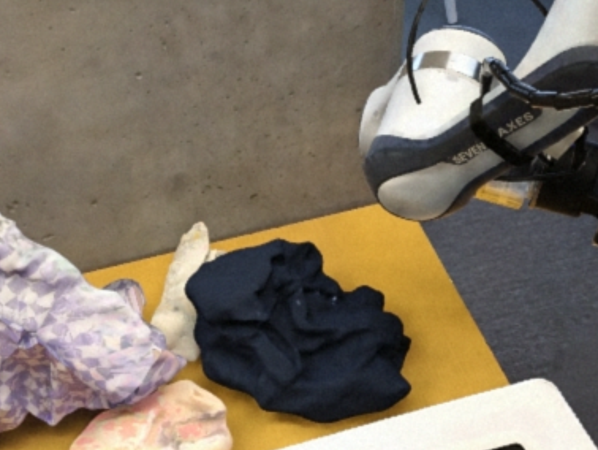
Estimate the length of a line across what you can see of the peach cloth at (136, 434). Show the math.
True size ~ 18.0 cm
Edges: (69, 448), (226, 417)
Size in the image = sqrt((226 - 69)**2 + (448 - 417)**2) = 160 px
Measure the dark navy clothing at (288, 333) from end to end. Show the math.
True size ~ 21.5 cm
Edges: (201, 354), (387, 311)
Size in the image = sqrt((387 - 201)**2 + (354 - 311)**2) = 191 px
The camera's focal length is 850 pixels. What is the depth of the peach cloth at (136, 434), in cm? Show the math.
Distance from the camera = focal length * true size / size in the image = 850 * 18.0 / 160 = 95.6 cm
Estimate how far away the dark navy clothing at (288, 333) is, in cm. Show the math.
Distance from the camera = focal length * true size / size in the image = 850 * 21.5 / 191 = 95.7 cm
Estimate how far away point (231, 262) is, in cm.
95.9
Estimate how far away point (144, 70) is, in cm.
94.5
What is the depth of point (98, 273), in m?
1.143
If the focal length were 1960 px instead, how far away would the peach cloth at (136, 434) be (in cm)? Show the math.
Distance from the camera = focal length * true size / size in the image = 1960 * 18.0 / 160 = 220.5 cm
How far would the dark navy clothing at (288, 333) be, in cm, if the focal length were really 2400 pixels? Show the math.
Distance from the camera = focal length * true size / size in the image = 2400 * 21.5 / 191 = 270.2 cm
